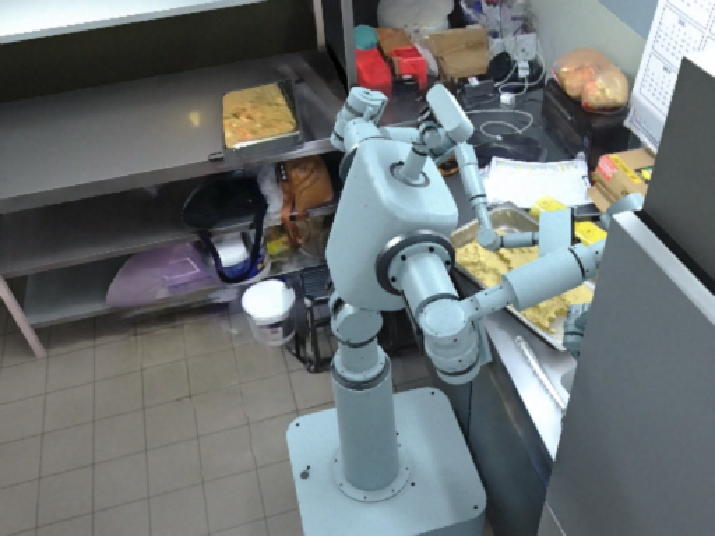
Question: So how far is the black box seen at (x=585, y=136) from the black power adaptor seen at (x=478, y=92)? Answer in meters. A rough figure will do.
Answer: roughly 0.6 m

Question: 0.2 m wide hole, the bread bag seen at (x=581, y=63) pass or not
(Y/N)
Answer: Y

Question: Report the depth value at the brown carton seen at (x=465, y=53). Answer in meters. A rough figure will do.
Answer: roughly 2.9 m

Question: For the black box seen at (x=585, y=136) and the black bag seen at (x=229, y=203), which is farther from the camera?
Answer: the black bag

